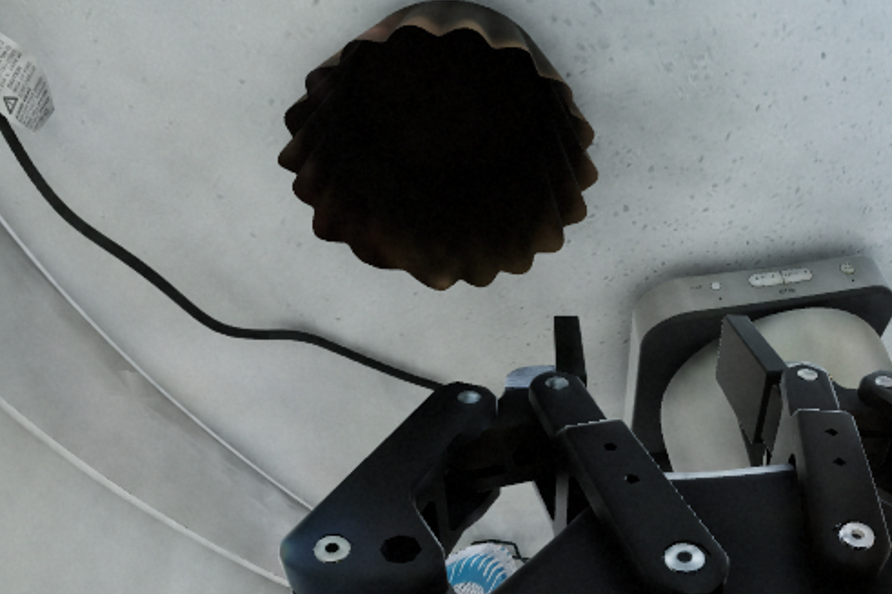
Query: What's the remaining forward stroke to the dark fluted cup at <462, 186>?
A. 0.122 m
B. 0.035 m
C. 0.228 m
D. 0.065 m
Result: A
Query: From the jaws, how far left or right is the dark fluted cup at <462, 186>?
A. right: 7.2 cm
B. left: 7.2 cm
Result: B
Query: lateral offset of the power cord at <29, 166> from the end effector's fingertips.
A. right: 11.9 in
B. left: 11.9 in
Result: B
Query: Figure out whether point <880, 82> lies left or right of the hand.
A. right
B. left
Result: A
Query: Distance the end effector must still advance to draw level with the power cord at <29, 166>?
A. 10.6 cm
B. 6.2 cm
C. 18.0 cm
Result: B
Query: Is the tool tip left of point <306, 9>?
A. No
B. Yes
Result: A
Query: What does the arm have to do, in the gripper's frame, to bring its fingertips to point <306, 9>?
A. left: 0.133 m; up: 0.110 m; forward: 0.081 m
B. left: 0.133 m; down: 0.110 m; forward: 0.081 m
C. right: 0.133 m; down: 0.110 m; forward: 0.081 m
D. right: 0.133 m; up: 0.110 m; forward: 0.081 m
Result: A
